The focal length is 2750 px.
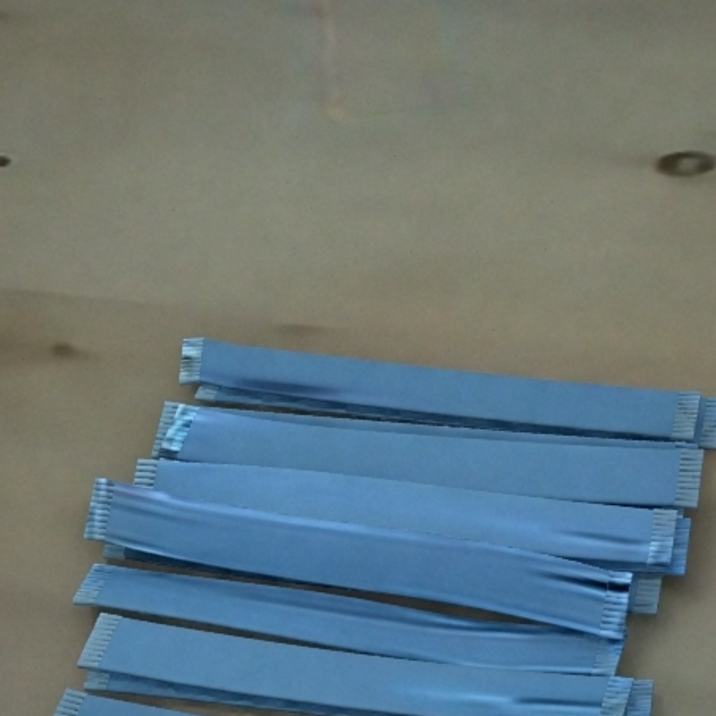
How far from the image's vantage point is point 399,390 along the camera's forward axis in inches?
17.81

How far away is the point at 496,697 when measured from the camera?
0.40 m

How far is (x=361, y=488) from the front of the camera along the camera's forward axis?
43.1 centimetres

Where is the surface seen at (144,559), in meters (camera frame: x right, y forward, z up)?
(-0.034, 0.438, -0.032)

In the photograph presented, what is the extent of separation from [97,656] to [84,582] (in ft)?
0.05

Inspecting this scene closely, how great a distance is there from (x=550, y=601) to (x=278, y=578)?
0.148 ft

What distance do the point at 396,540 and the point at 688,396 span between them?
56 millimetres

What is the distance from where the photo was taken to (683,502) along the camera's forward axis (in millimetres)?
422

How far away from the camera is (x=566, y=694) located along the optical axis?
0.40 metres

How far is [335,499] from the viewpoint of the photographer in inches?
16.94

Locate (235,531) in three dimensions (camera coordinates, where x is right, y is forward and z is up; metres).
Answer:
(-0.019, 0.429, -0.027)

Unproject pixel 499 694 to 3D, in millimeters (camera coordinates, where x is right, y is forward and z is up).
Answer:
(21, 405, -50)

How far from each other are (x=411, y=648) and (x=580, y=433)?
5.1 cm

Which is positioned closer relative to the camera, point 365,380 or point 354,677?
point 354,677

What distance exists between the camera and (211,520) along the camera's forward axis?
43.1cm

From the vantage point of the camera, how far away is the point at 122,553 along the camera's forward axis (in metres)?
0.44

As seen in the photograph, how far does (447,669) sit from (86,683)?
56 mm

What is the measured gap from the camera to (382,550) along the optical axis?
0.42m

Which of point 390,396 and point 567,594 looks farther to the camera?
point 390,396

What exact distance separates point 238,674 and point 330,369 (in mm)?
65

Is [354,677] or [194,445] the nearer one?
[354,677]
